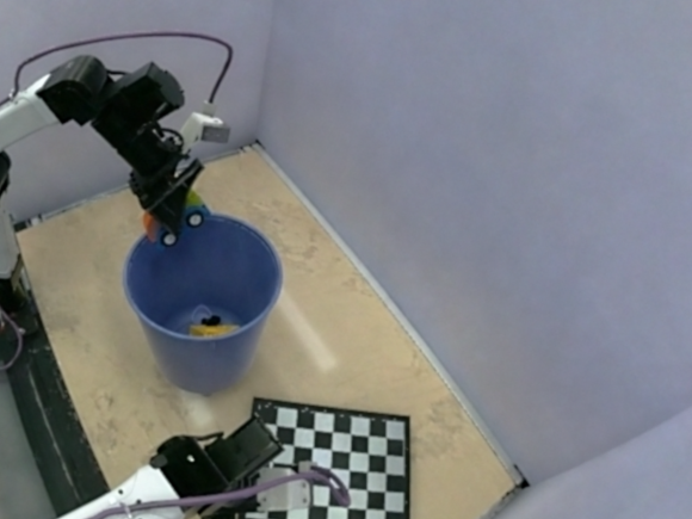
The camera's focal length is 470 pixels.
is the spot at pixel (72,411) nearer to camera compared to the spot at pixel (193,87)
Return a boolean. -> True
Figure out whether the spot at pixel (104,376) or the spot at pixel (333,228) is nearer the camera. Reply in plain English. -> That would be the spot at pixel (104,376).
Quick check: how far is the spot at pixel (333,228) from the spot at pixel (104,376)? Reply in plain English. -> roughly 674 mm
